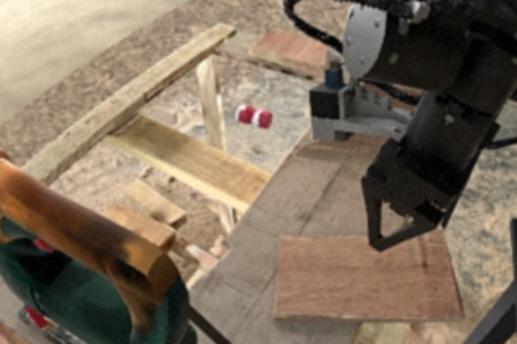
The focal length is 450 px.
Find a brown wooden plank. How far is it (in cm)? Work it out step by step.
Position in the image: (403, 291)
Edge pixels: (276, 277), (453, 274)
Span in pixels = sqrt((453 - 276)**2 + (277 - 274)**2) = 177 px
True span ~ 20.5 cm
Depth = focal length * true span / span in pixels = 450 * 20.5 / 177 = 52.1 cm
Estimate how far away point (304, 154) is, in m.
0.64
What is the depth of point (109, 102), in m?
0.68
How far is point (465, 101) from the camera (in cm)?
29.0
